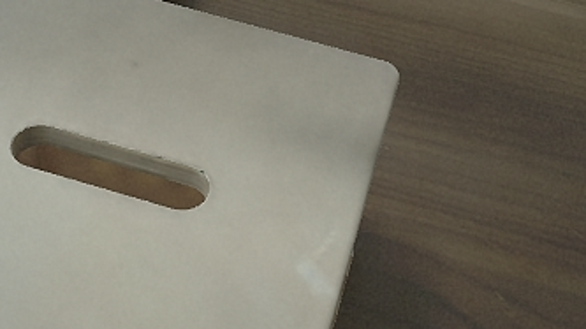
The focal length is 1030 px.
The distance from the camera to the surface at (479, 85) comes out to 50.2 cm.
The surface at (254, 310) lies at roughly 27.6 cm from the camera.
The surface at (20, 236) appears at a camera distance of 28.2 cm.
The real-world distance between the surface at (396, 259) and the surface at (254, 310) is approximately 16.3 cm.
Of the surface at (396, 259) and the surface at (300, 27), the one farther from the camera is the surface at (300, 27).
A straight line from the surface at (479, 85) to the surface at (384, 111) would be 18.5 cm long.
By my estimate, the surface at (159, 109) is 31.7 cm from the camera.
